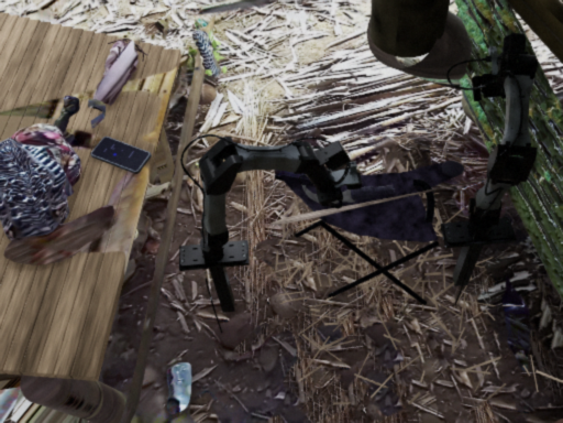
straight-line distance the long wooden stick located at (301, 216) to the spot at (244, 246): 0.2 m
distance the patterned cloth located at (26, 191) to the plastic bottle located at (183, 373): 0.8 m
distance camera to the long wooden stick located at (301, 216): 2.0 m
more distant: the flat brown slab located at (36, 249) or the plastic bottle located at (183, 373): the plastic bottle
